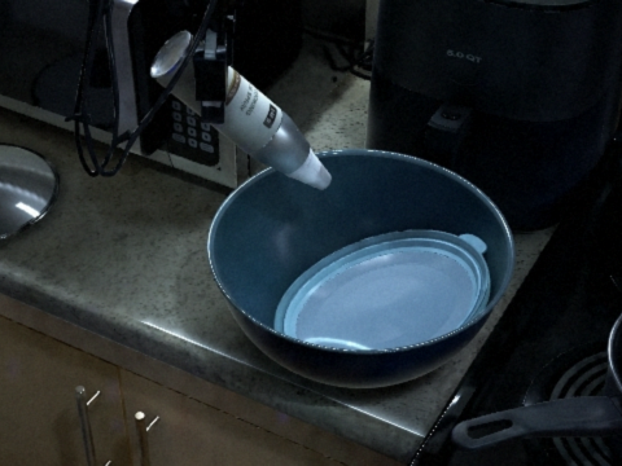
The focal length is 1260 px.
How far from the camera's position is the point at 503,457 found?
1123mm

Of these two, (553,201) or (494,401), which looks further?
(553,201)

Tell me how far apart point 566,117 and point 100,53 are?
0.519 m

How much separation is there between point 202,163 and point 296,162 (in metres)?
0.272

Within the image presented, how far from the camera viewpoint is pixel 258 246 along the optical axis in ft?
4.331

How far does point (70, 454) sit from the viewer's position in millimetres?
1598

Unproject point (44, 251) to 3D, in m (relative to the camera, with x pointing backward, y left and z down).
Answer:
(-1.403, 0.298, 0.021)

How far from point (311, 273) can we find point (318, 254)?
0.087 ft

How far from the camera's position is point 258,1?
52.96 inches

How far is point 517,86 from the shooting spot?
1.302 meters

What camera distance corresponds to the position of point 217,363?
4.200 feet

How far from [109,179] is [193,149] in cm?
13.0

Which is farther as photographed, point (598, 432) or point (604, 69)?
point (604, 69)

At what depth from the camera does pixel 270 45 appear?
1.404 metres

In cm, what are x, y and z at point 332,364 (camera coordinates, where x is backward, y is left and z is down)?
(-113.8, -1.9, 11.8)

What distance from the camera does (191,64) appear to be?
111.0 cm

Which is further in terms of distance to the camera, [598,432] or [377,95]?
[377,95]
